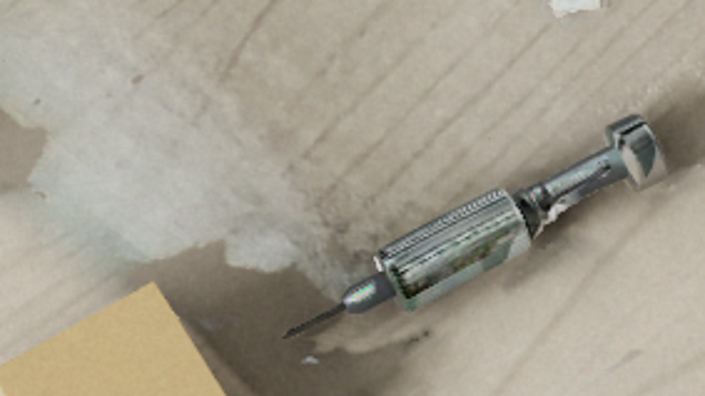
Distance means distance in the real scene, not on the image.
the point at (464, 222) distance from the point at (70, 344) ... 10 cm.
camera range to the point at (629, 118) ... 136 cm.
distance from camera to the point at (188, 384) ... 132 cm.
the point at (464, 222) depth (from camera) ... 135 cm.
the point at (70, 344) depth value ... 132 cm.
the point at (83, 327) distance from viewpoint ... 133 cm.
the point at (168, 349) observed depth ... 132 cm.
